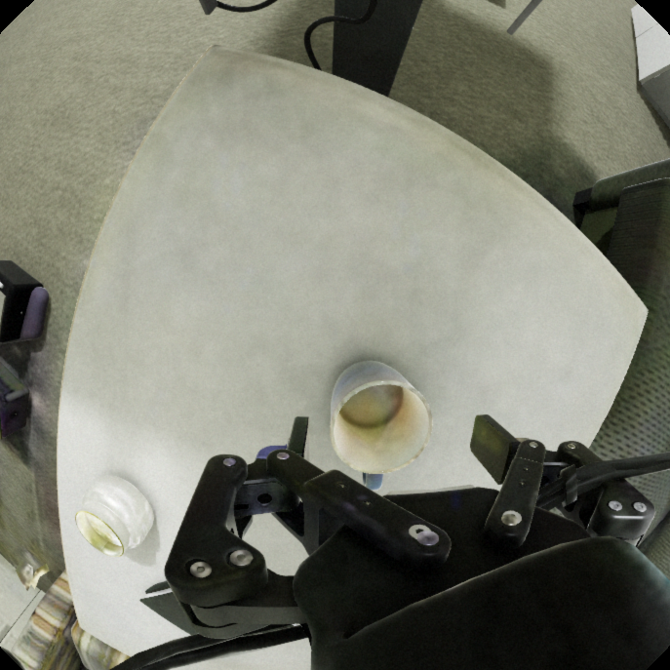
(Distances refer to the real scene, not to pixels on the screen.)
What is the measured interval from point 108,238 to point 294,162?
6.79 inches

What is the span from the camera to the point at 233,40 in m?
0.55

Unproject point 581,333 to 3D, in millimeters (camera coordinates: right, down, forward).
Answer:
(241, -3, 239)

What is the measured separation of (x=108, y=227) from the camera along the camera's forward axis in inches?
8.38

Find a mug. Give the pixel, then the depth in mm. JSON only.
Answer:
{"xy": [362, 410], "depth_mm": 235}

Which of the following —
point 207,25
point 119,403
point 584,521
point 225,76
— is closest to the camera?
point 584,521

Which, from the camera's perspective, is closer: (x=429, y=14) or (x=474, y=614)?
(x=474, y=614)

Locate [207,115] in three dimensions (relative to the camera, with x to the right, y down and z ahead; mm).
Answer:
(-107, -184, 202)

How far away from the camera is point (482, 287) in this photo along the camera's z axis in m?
0.23

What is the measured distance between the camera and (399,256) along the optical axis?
0.23 metres

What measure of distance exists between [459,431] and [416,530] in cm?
21.0

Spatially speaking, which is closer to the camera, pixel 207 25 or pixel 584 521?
pixel 584 521

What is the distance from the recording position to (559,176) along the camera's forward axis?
63.4 cm

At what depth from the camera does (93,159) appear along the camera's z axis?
1.934 feet

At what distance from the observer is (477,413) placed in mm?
247

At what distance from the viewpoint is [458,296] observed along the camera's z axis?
23.1 cm

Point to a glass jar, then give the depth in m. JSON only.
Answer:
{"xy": [103, 525], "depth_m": 0.211}

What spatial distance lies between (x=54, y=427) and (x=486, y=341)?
1.18 m

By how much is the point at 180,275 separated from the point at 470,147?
0.849 ft
